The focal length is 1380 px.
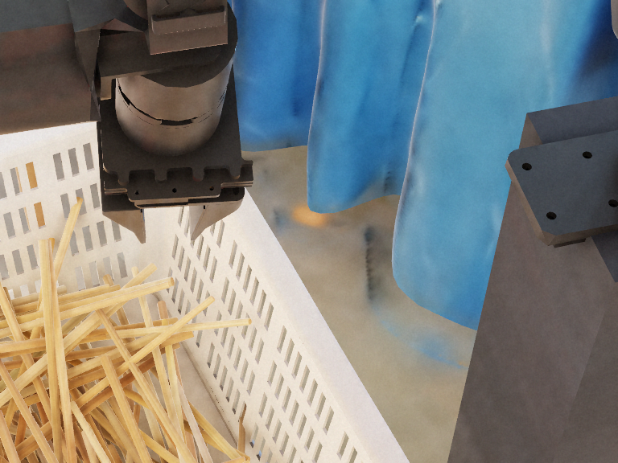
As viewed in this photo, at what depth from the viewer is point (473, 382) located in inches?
43.54

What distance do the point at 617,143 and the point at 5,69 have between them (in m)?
0.40

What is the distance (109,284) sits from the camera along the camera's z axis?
43.98 inches

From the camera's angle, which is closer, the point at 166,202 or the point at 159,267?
the point at 166,202

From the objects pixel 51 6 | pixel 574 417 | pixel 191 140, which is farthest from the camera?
pixel 574 417

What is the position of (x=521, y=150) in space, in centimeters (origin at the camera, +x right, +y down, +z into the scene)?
(13.1, -5.0, 84.9)

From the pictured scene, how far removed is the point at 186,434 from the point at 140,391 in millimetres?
54

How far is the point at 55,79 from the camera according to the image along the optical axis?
0.63m

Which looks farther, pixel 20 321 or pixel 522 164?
pixel 20 321

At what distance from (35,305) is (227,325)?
0.17 m

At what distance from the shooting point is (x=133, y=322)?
114.2cm

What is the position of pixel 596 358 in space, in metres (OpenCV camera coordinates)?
(0.180, 0.079, 0.861)

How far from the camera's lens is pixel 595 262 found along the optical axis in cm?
82.0

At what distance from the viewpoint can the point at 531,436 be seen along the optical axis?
994mm

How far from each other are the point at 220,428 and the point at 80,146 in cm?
24.7

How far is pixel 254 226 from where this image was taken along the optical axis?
98.2 centimetres

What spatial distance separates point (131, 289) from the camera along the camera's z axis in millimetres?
1013

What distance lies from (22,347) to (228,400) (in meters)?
0.17

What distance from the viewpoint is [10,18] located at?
24.28 inches

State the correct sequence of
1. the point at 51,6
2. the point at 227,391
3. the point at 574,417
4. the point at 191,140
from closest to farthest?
1. the point at 51,6
2. the point at 191,140
3. the point at 574,417
4. the point at 227,391

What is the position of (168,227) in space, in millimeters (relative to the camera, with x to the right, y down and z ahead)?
(-112, -3, 1103)

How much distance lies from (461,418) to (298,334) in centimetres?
27.8
